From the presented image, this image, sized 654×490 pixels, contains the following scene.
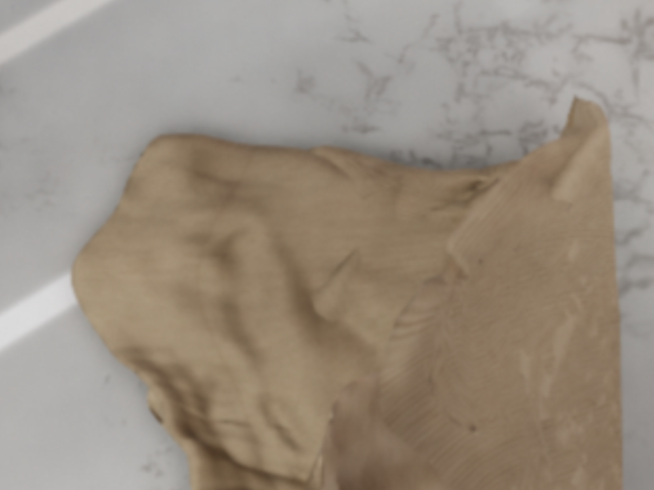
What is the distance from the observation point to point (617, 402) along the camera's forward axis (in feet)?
0.559

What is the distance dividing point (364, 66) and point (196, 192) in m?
0.086

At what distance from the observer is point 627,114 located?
0.281 metres

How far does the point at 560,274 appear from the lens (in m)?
0.156

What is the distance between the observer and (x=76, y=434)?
0.260 metres

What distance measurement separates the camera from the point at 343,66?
280mm

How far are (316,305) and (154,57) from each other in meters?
0.122

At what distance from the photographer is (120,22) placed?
0.914ft

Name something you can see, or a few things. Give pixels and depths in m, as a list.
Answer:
- crumpled beige cloth [327,337]: 0.260 m

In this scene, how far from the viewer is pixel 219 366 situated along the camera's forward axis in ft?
0.844

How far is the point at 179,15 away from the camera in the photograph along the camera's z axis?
28.0 centimetres

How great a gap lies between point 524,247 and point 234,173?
14.6 centimetres

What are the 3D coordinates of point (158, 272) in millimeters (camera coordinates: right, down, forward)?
(-64, 10, 260)

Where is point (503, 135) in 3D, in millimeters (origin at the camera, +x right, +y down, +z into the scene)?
(70, -45, 279)

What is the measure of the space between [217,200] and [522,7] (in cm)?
14.9
